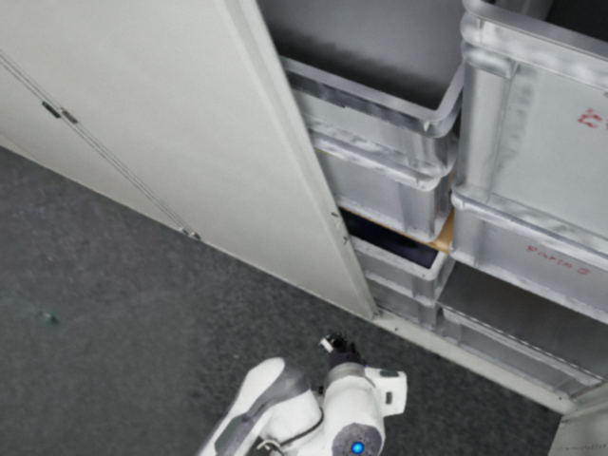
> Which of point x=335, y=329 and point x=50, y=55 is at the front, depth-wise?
Point x=50, y=55.
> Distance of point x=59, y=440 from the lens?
Approximately 2.40 m.
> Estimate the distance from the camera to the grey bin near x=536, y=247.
Approximately 1.05 m.
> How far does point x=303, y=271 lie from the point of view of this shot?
Approximately 2.03 m.
